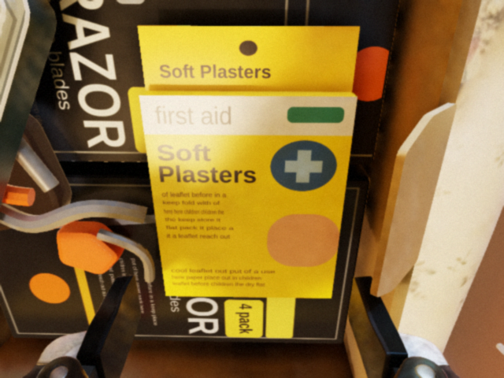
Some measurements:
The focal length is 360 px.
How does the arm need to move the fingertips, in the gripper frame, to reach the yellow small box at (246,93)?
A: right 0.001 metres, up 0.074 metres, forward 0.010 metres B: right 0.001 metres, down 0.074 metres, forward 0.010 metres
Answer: A
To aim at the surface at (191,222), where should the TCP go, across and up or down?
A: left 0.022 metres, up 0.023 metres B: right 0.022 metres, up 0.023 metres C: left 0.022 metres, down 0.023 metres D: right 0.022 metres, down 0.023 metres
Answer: A
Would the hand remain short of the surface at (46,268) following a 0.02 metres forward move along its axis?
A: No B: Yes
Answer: B
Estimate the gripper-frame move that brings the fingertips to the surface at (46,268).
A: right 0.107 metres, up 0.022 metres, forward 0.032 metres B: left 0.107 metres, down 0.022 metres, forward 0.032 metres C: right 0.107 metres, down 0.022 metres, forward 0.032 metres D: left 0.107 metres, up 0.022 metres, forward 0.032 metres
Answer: B
